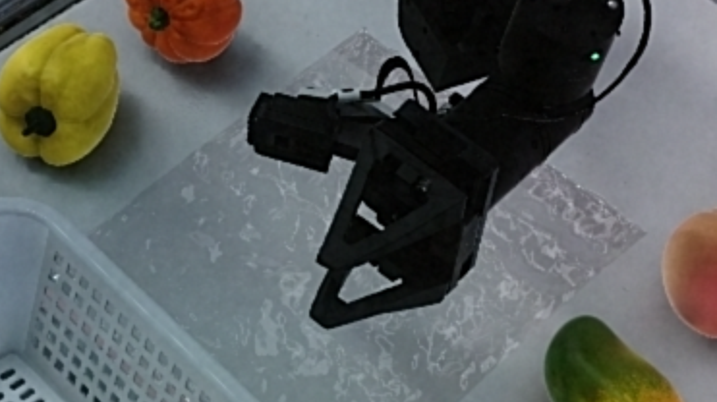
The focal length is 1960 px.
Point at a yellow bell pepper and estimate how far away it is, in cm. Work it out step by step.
Location: (53, 114)
Edge pixels: (37, 156), (77, 25)
Span in the image = √((77 - 37)² + (156 - 25)²) = 137 px
Actual span ≈ 9.1 cm
Distance = focal length · actual span / span in the image = 1960 · 9.1 / 137 = 130.2 cm
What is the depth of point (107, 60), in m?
1.259
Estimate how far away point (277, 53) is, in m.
1.359
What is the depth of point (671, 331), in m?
1.243
